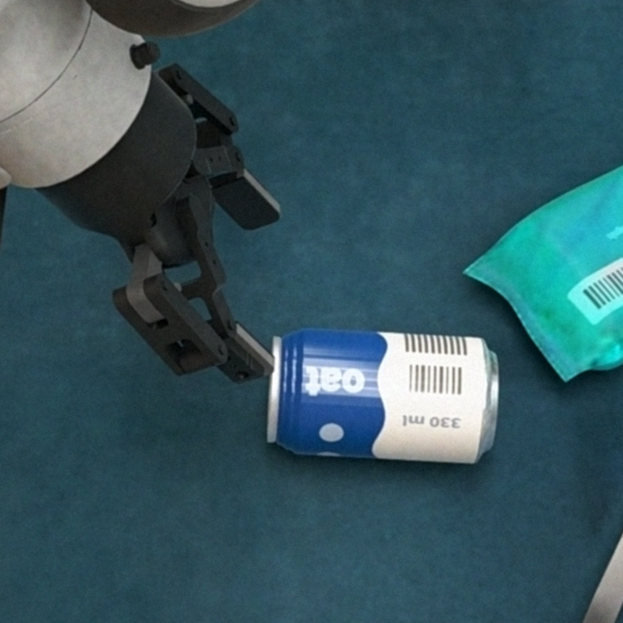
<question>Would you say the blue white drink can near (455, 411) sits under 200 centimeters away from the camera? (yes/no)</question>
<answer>yes</answer>
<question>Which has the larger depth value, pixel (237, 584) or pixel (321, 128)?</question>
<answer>Measured from the camera, the farther of pixel (237, 584) and pixel (321, 128) is pixel (321, 128).</answer>
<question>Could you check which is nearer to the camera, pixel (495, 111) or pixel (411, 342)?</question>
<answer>Weighing pixel (495, 111) against pixel (411, 342) for camera distance, the nearer is pixel (411, 342).</answer>
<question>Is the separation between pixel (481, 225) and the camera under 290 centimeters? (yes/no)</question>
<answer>yes</answer>
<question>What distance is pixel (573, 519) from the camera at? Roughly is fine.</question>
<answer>From the viewpoint of this photo, pixel (573, 519) is 120 centimeters away.</answer>
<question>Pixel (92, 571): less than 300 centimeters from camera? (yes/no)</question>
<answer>yes</answer>
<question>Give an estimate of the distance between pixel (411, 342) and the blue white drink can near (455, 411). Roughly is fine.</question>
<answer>The distance of pixel (411, 342) from the blue white drink can near (455, 411) is about 4 centimeters.</answer>
